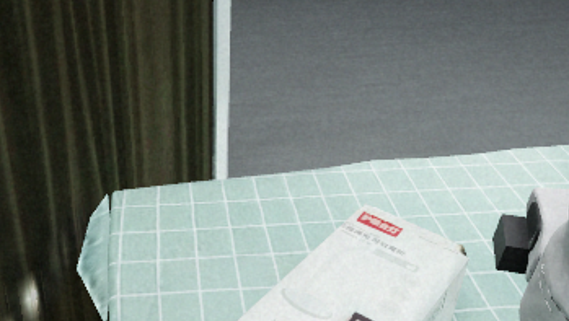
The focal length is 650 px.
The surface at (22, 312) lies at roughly 0.826 meters from the camera.
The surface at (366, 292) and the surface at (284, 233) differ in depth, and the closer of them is the surface at (366, 292).
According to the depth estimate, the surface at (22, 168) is 0.737 meters from the camera.
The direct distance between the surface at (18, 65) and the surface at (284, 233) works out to 0.344 meters.
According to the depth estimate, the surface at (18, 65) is 0.682 meters from the camera.
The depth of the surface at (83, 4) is 0.721 meters.
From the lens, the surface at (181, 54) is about 0.894 meters away.
